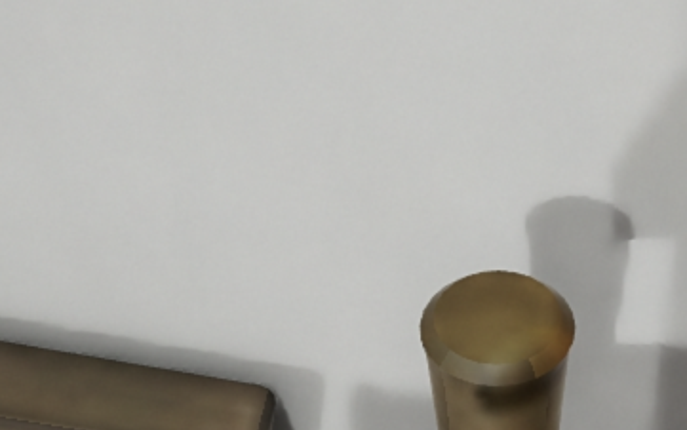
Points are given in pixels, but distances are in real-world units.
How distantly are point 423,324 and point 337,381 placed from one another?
0.090 metres

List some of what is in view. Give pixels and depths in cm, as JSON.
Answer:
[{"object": "brown handled chisel", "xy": [499, 371], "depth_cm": 13.3}]

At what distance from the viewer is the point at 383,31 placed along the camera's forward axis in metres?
0.188

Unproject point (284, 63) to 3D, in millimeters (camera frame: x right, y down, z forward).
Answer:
(-8, -21, 193)

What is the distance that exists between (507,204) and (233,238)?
42 millimetres

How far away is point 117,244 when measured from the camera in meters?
0.217

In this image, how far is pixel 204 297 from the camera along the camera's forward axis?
221 millimetres

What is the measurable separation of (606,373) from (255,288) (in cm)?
5.7

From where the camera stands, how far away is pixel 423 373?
8.82 inches

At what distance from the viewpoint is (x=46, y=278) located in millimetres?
223

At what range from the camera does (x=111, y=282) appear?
22.1 cm

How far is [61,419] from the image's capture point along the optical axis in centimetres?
21.8

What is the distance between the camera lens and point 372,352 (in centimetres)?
22.3

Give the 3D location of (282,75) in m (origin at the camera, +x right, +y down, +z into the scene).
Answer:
(-0.008, -0.019, 0.194)
